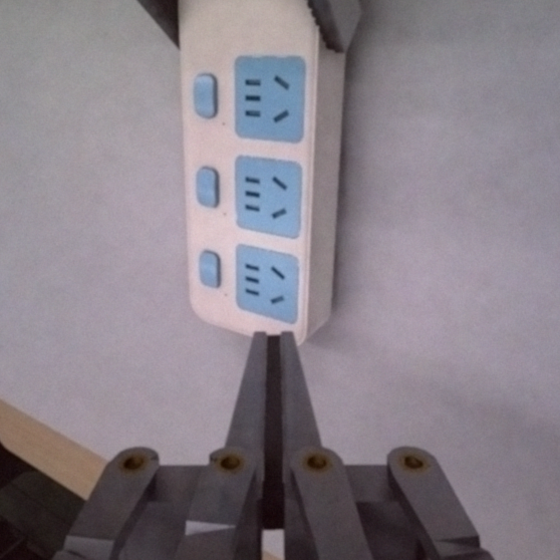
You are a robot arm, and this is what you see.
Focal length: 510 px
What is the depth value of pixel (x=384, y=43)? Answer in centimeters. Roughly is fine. ~21 centimeters
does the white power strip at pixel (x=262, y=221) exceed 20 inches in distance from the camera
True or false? False
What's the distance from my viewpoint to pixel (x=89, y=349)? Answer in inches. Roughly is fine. ~16 inches
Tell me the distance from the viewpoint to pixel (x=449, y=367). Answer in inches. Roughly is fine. ~10 inches
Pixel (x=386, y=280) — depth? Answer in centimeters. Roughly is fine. ~25 centimeters
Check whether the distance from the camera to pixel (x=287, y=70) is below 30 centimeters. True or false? True
